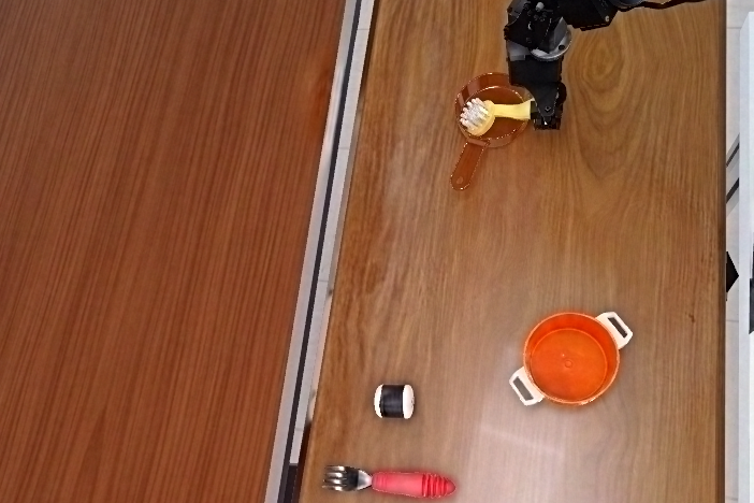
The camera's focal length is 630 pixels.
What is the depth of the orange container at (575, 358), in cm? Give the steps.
True size ≈ 8.8 cm
Opposite edges: (570, 311), (570, 406)
Size in the image = 406 - 311 = 95 px
Depth = focal length * true size / size in the image = 630 * 8.8 / 95 = 58.4 cm
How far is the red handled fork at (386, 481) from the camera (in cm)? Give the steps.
True size ≈ 11.1 cm
Opposite edges: (347, 479), (456, 487)
Size in the image = sqrt((456 - 347)^2 + (487 - 479)^2) = 109 px
Depth = focal length * true size / size in the image = 630 * 11.1 / 109 = 64.2 cm
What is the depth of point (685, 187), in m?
0.64
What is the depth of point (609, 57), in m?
0.70
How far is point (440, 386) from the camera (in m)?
0.64
